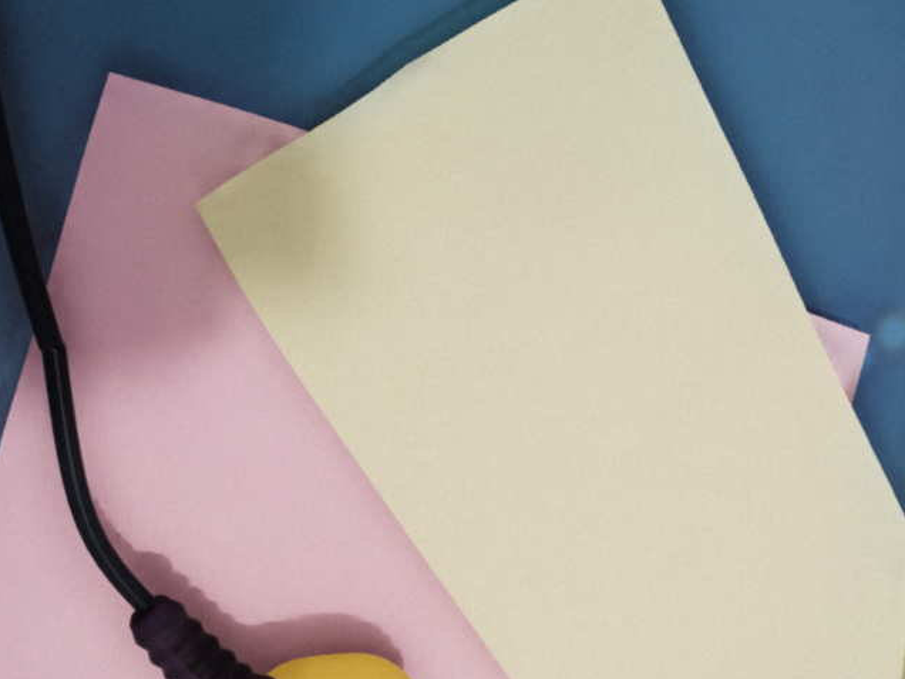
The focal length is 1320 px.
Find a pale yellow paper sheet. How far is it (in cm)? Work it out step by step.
Position in the image: (586, 282)
Edges: (435, 574), (823, 347)
Span in the image = √((823 − 435)² + (574 − 347)²) = 450 px
True span ≈ 6.2 cm
Depth = focal length × true span ÷ span in the image = 1320 × 6.2 ÷ 450 = 18.2 cm
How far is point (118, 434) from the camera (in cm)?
17.8
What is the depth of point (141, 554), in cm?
18.5
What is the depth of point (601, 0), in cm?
15.6
